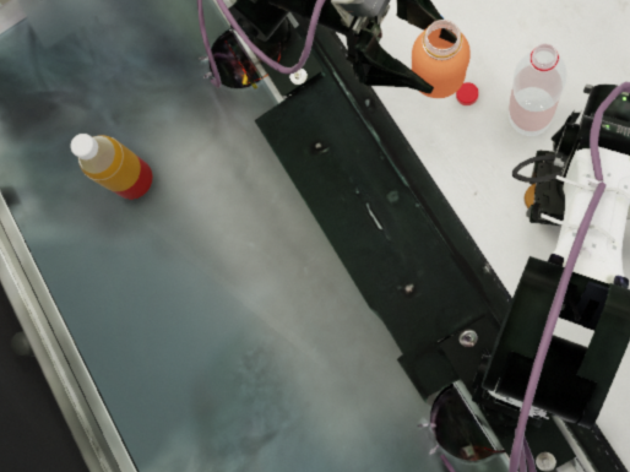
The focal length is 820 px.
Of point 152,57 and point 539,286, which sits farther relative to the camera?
point 152,57

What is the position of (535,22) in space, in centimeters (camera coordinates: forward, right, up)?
(116.3, 31.1, 30.2)

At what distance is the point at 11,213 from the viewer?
4.046 feet

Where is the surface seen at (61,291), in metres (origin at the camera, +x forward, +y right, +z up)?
(1.194, -0.371, -0.081)

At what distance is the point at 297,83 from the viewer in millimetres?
1174

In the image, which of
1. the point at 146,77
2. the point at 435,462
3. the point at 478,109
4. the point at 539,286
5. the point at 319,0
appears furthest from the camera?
the point at 146,77

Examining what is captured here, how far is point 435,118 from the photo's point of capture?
1.160m

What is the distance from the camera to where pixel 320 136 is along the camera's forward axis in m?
1.173

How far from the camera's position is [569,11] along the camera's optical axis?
3.799 ft

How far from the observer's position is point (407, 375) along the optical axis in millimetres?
1096

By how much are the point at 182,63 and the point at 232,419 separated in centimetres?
53.1

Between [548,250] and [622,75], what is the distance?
0.868ft

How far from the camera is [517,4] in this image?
1.171 meters

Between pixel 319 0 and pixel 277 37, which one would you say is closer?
pixel 319 0

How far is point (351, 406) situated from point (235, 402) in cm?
15.7

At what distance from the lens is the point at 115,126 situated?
4.030ft

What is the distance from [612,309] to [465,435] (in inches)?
19.06
